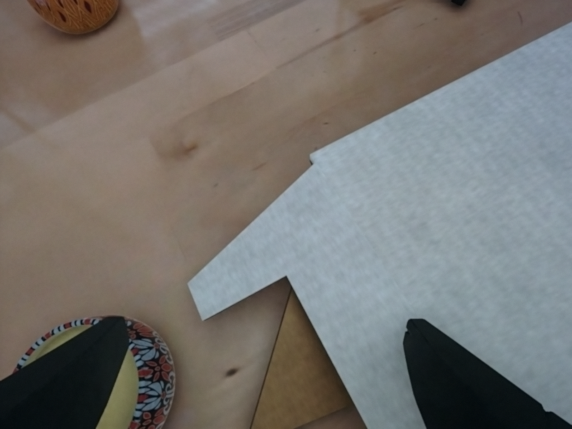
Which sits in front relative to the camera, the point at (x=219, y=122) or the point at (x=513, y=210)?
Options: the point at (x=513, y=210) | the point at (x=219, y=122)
the point at (x=513, y=210)
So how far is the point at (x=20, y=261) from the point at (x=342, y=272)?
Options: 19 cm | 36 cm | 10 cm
19 cm
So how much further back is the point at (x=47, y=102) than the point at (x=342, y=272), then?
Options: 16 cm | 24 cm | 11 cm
11 cm
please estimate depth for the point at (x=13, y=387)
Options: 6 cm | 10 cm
6 cm
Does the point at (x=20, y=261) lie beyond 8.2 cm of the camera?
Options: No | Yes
Yes
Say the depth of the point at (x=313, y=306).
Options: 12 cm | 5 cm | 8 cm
12 cm
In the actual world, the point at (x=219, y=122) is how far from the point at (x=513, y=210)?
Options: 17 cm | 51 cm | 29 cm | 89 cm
17 cm
